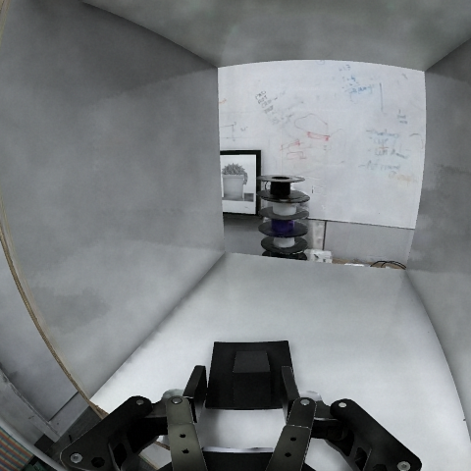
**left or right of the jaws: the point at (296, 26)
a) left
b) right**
b) right

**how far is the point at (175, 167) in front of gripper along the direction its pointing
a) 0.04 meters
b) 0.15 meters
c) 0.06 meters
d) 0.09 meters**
d) 0.09 meters

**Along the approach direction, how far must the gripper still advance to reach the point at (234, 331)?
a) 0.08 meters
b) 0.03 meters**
a) 0.08 meters

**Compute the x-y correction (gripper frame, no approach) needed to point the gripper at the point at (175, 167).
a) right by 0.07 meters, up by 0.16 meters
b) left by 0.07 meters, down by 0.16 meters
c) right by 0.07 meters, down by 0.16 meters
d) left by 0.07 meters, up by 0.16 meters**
d) left by 0.07 meters, up by 0.16 meters

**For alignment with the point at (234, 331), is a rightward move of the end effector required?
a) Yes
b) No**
b) No

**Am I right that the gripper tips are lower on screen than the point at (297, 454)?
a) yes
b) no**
b) no

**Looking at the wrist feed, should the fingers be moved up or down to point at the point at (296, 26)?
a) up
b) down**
a) up

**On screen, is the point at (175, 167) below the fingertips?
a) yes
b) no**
b) no

